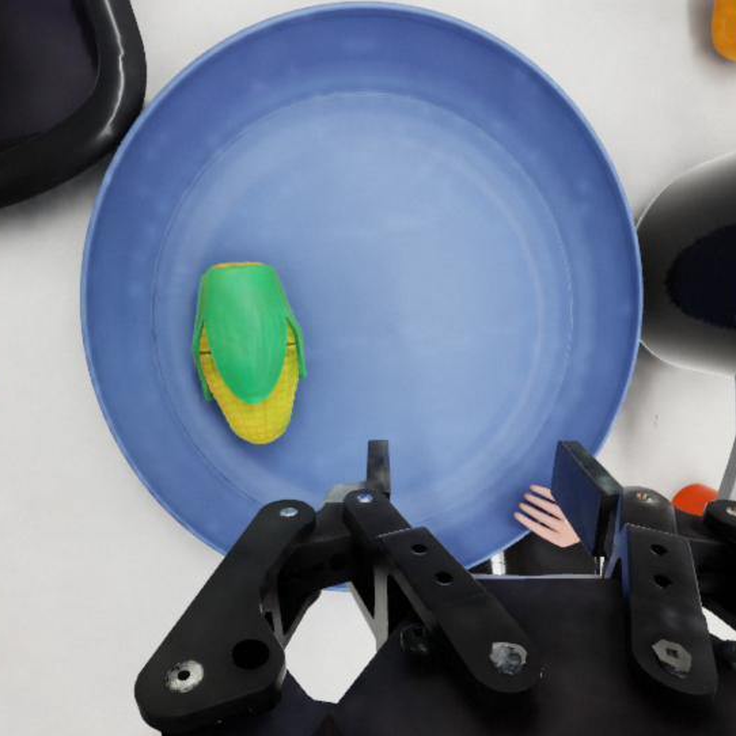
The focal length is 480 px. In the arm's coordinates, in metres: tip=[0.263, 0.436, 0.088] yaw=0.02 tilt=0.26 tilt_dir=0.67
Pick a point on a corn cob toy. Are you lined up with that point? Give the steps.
Corn cob toy: pixel (249, 327)
Going straight down, the gripper lands at: (407, 405)
Gap right in the picture ≈ -0.077 m
Gap up in the picture ≈ 0.044 m
Picture right, in the arm's axes = (cos(yaw), sin(yaw)) = (cos(0.02), sin(0.02)) = (1.000, 0.020)
Picture up, in the arm's axes = (-sin(yaw), cos(yaw)) = (-0.020, 1.000)
Move = gap right × picture right + gap up × picture up = -0.077 × (1.000, 0.020) + 0.044 × (-0.020, 1.000) = (-0.078, 0.042) m
New position = tip + move = (0.263, 0.436) + (-0.078, 0.042) = (0.185, 0.478) m
Length of the move = √((-0.078)² + 0.042²) = 0.089 m
Lined up (within 0.02 m)? 0.089 ≥ 0.02, so no
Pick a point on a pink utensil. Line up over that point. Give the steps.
Pink utensil: pixel (565, 530)
Going straight down, the gripper lands at: (407, 405)
Gap right in the picture ≈ 0.076 m
Gap up in the picture ≈ -0.062 m
Picture right, in the arm's axes = (cos(yaw), sin(yaw)) = (cos(0.02), sin(0.02)) = (1.000, 0.020)
Picture up, in the arm's axes = (-sin(yaw), cos(yaw)) = (-0.020, 1.000)
Move = gap right × picture right + gap up × picture up = 0.076 × (1.000, 0.020) + (-0.062) × (-0.020, 1.000) = (0.077, -0.060) m
New position = tip + move = (0.263, 0.436) + (0.077, -0.060) = (0.340, 0.376) m
Length of the move = √(0.077² + (-0.060)²) = 0.098 m
Already lined up (within 0.02 m)? 0.098 ≥ 0.02, so no
